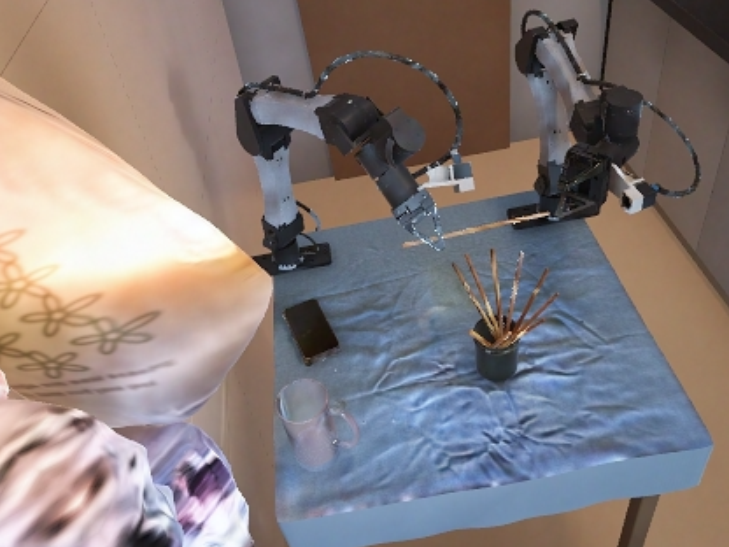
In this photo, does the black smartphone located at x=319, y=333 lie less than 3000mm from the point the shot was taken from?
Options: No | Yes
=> Yes
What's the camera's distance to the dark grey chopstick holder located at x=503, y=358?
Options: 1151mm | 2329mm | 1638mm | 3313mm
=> 1151mm
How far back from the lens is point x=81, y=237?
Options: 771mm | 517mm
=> 517mm
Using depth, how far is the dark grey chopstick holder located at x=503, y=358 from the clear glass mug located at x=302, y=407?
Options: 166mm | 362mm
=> 362mm
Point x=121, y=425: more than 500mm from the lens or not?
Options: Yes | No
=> Yes
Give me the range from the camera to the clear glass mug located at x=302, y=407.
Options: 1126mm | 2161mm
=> 1126mm
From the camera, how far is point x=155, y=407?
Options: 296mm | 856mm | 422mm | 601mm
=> 601mm
